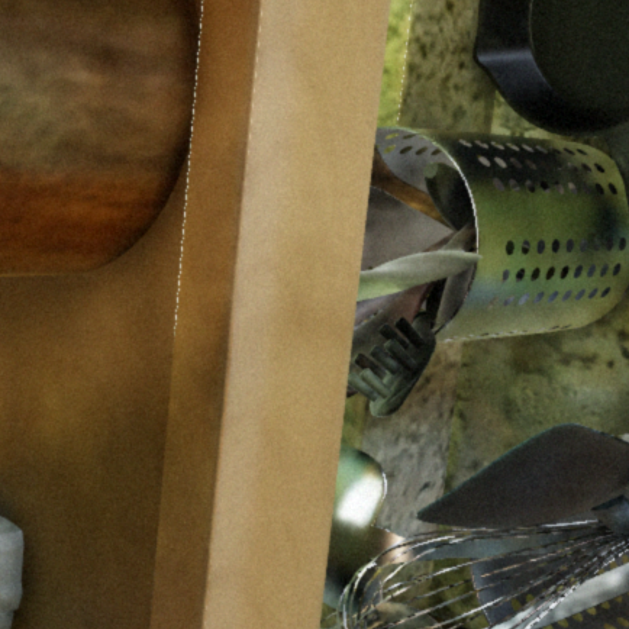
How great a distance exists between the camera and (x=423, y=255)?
1.911 feet

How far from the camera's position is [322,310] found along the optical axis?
0.927 ft

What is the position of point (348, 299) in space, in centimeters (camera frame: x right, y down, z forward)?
(0.8, -0.4, 28.9)

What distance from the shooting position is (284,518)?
0.939 ft

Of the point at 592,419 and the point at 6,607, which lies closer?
the point at 6,607

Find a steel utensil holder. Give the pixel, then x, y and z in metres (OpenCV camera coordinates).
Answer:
(596,242), at (0.174, -0.044, 0.776)

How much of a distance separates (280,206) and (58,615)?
12.8 cm

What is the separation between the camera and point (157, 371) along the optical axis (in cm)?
28.4

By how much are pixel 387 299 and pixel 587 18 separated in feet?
0.74

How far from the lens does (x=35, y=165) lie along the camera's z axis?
0.799 feet

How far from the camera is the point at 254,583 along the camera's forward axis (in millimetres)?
282

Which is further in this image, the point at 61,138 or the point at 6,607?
the point at 6,607

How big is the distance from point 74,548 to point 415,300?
0.39 meters

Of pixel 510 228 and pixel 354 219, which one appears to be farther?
pixel 510 228

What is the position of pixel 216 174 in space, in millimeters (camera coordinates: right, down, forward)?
(-21, -30, 263)

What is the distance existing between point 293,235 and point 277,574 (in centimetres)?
8.1

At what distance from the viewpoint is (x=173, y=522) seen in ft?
0.91

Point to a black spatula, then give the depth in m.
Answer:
[506,492], 0.514 m

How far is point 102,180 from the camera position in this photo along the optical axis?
258 mm
